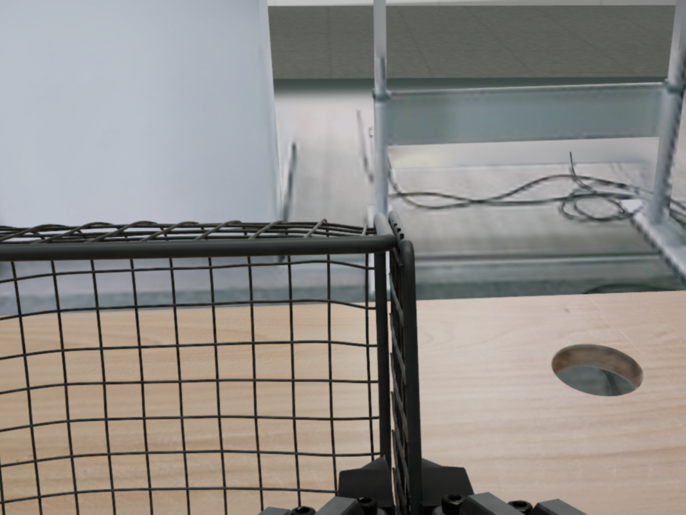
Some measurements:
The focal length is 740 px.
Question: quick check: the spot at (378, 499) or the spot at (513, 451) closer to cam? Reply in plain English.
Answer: Checking the spot at (378, 499) against the spot at (513, 451), the one with less depth is the spot at (378, 499).

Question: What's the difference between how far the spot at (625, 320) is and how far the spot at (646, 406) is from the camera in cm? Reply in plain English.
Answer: In this image, the spot at (625, 320) is behind the spot at (646, 406) by roughly 7.4cm.

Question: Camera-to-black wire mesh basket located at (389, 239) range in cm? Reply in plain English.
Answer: Relative to the camera, the black wire mesh basket located at (389, 239) sits at a depth of 15.5cm.

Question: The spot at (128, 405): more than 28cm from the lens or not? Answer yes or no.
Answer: Yes

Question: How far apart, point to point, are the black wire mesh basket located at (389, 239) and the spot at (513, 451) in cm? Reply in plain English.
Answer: The direct distance between the black wire mesh basket located at (389, 239) and the spot at (513, 451) works out to 23.8cm.

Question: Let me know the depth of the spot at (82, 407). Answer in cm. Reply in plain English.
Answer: Seen from the camera, the spot at (82, 407) lies at a depth of 40.1cm.

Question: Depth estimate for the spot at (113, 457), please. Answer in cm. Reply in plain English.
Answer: The image puts the spot at (113, 457) at a depth of 36.5cm.

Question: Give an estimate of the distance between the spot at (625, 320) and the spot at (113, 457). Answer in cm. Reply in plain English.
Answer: As the crow flies, the spot at (625, 320) to the spot at (113, 457) is 31.0cm.

